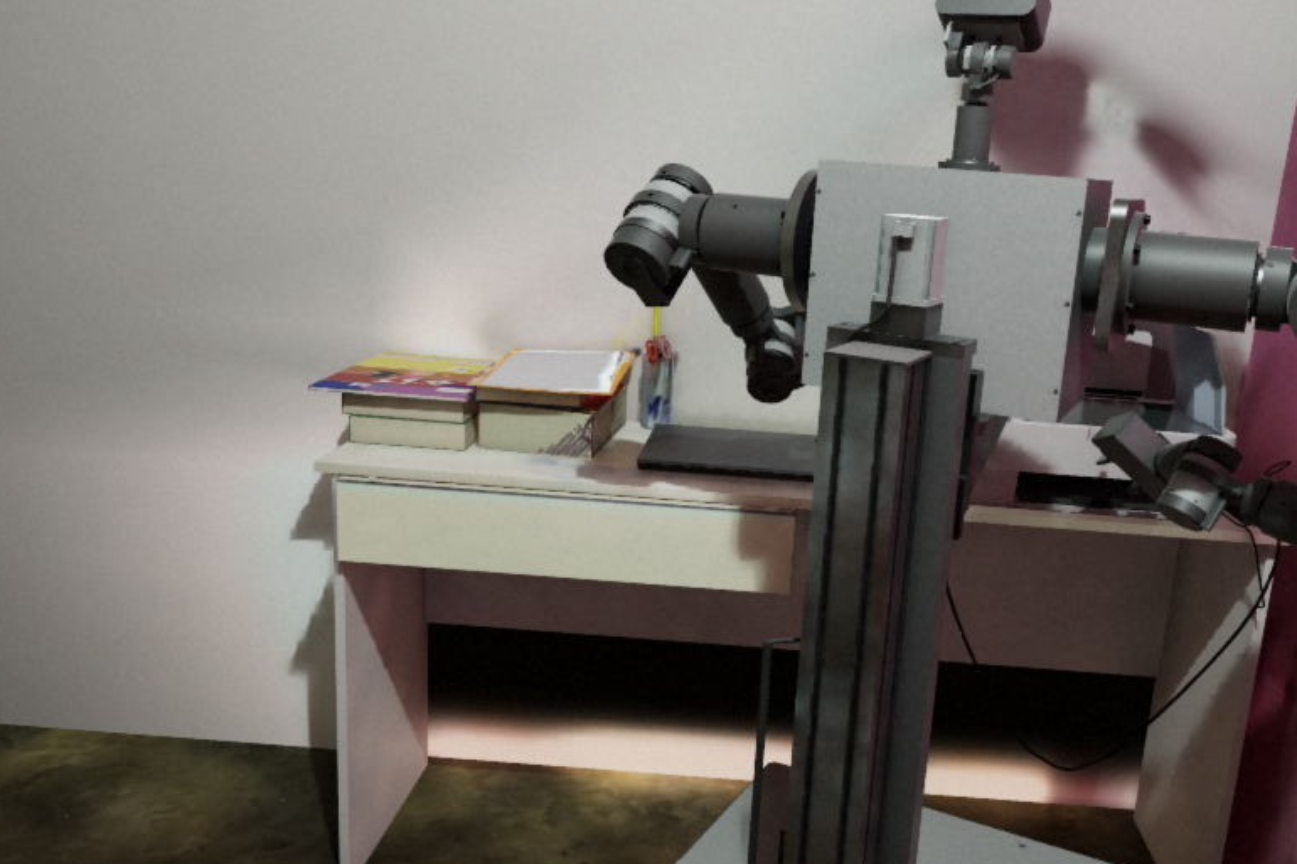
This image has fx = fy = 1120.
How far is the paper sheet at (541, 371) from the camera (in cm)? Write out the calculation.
Real size ≈ 20.1 cm
Edges: (493, 371), (616, 371)
Size in pixels = 616 − 493 = 123 px
Depth = focal length × real size / size in pixels = 1120 × 20.1 / 123 = 183.0 cm
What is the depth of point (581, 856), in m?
1.975
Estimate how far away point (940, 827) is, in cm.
158.0
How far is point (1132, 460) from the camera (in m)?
1.484
